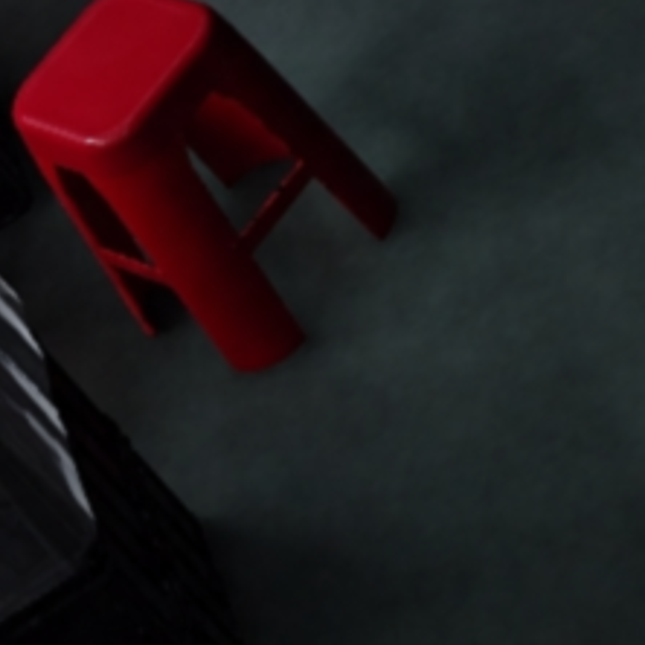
* **depth of the red plastic stool @ x=140, y=47:** 15.2ft
* **d(the red plastic stool @ x=140, y=47, the surface at x=68, y=199):** 0.9ft
* **real distance the surface at x=553, y=475 to the surface at x=225, y=457:** 1.9ft
* **far object the surface at x=68, y=199 vs the surface at x=97, y=611:** the surface at x=68, y=199
* **the surface at x=393, y=321 camera depth:** 15.4ft
* **direct distance the surface at x=97, y=611–the surface at x=393, y=321:** 2.9ft
* **real distance the surface at x=169, y=225 to the surface at x=428, y=390:** 1.5ft
* **camera depth of the surface at x=428, y=390:** 15.0ft
